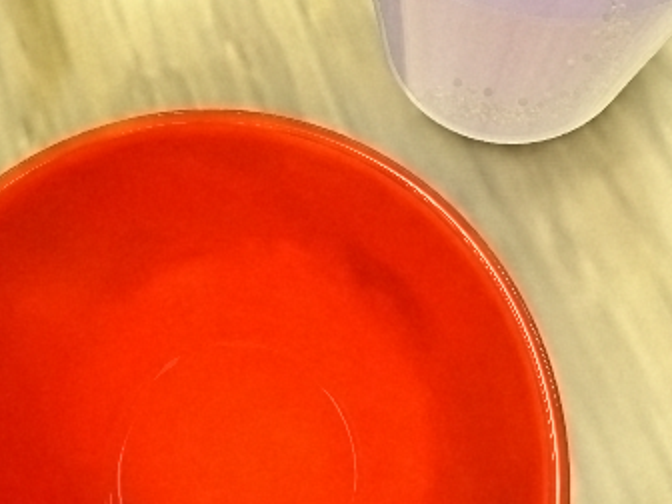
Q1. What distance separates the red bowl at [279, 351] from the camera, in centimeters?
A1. Roughly 19.2 centimeters

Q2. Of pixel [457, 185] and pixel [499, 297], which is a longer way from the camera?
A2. Pixel [457, 185]

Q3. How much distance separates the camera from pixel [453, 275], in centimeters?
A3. Roughly 15.4 centimeters

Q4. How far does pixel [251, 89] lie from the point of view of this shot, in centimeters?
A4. Roughly 21.1 centimeters

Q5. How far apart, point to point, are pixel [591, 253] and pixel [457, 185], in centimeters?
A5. Roughly 3.1 centimeters

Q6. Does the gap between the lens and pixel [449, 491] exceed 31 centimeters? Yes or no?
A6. No

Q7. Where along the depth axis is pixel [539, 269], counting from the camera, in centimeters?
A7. Roughly 19.7 centimeters

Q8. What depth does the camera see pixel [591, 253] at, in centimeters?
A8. Roughly 19.8 centimeters

